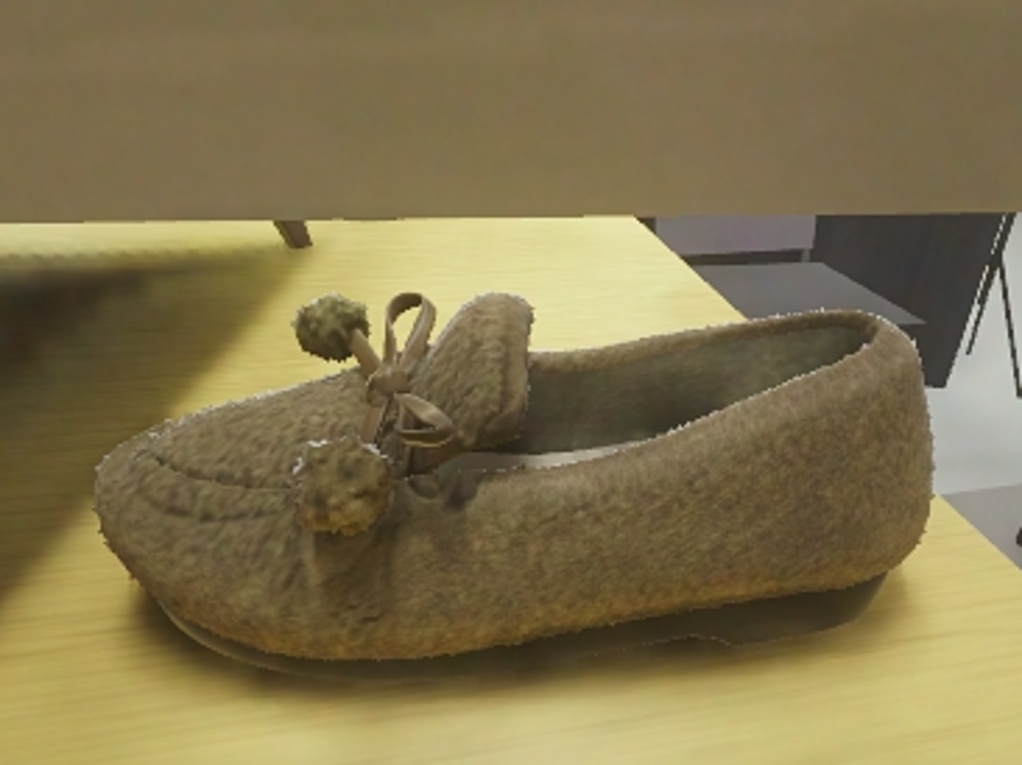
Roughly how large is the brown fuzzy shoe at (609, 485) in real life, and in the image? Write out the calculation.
Actual size ≈ 22.7 cm
Edge pixels: (95, 485), (932, 485)
Apparent size = 932 − 95 = 837 px
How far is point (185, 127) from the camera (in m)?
0.070
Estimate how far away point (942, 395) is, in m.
1.888
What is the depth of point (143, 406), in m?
0.293
